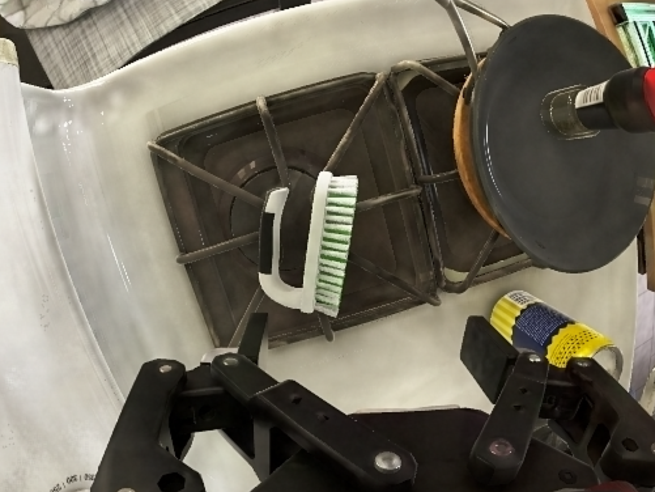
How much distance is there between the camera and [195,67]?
0.290 meters

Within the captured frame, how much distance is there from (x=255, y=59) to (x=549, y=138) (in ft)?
0.857

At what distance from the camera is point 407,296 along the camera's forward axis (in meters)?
0.355

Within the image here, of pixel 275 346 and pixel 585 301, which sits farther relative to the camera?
pixel 585 301

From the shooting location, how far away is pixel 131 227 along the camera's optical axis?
314mm

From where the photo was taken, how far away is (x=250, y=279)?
1.164 ft

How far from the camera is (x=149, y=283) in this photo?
1.063 feet

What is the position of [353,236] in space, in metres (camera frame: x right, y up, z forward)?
(0.025, 0.009, 0.356)

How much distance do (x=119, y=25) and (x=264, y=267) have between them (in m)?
0.433

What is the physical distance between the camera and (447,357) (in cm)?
36.6

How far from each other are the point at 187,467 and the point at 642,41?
841 mm

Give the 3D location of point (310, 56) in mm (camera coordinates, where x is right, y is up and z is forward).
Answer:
(-13, 166, 306)

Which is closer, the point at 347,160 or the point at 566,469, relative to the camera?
the point at 566,469

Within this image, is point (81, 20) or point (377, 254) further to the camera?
point (81, 20)

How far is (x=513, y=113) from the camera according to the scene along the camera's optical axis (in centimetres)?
27.3

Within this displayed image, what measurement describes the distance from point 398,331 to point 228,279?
0.170 metres

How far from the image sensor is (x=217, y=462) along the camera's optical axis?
356 mm
